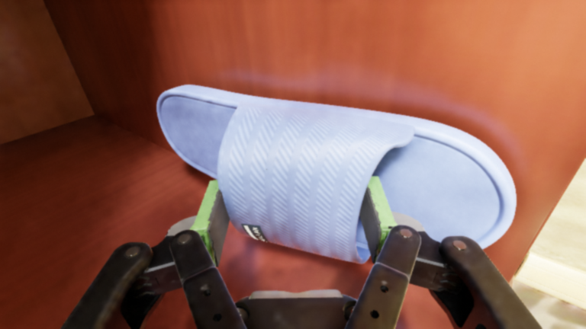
The camera sees the surface at [156, 295] at a depth of 11 cm.
Taking depth into account, the blue sandal located at [292, 169] and the surface at [303, 13] are 9 cm apart.
The Euclidean distance from the surface at [490, 208] to the surface at [152, 7] measures 28 cm.
